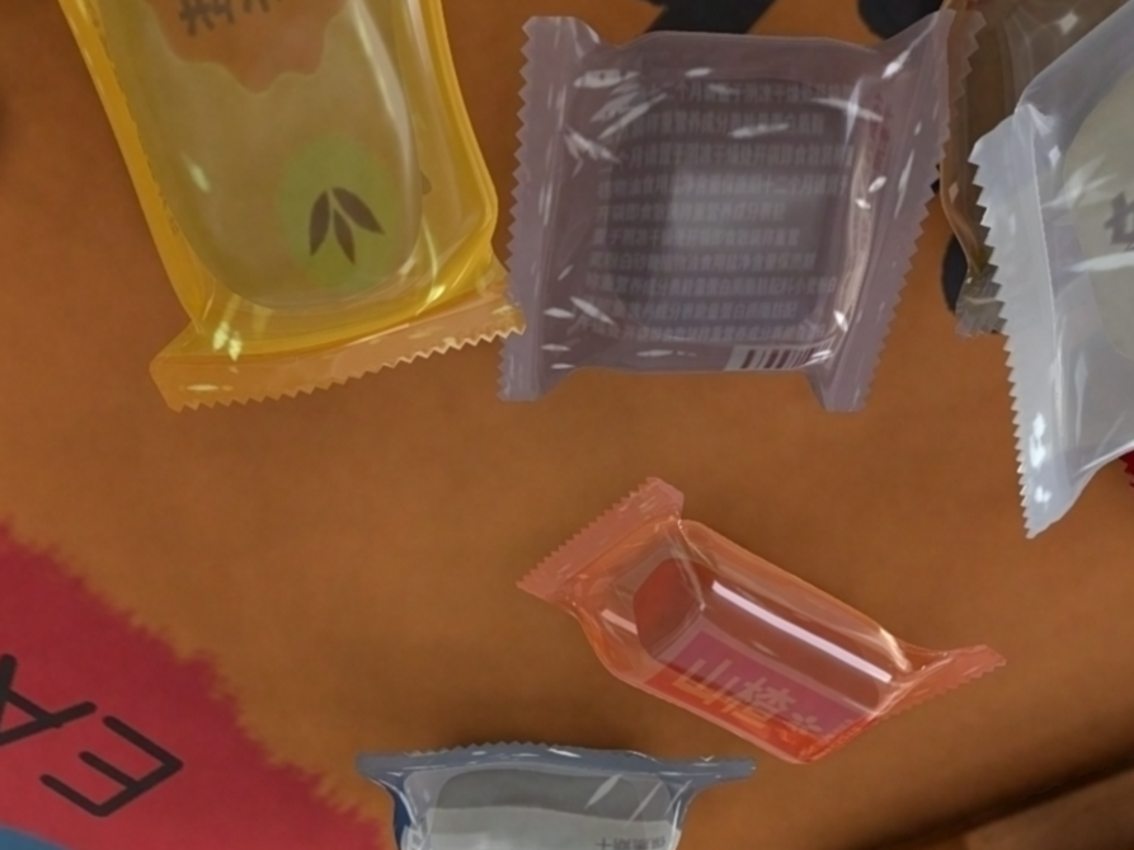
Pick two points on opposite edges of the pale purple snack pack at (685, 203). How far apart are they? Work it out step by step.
Real size ≈ 5.6 cm
Endpoints: (514, 197), (928, 212)
Size in the image = √((928 - 514)² + (212 - 197)²) = 414 px
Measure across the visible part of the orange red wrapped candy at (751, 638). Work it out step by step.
Real size ≈ 2.9 cm
Endpoints: (710, 721), (786, 571)
Size in the image = √((786 - 710)² + (721 - 571)²) = 168 px
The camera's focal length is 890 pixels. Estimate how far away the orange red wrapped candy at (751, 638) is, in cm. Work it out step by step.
Depth = focal length × real size / size in the image = 890 × 2.9 / 168 = 15.4 cm
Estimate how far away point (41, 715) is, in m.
0.175
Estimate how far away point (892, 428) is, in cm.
15.0
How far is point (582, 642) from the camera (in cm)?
17.1
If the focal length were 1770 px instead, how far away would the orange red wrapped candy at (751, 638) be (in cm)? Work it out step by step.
Depth = focal length × real size / size in the image = 1770 × 2.9 / 168 = 30.6 cm
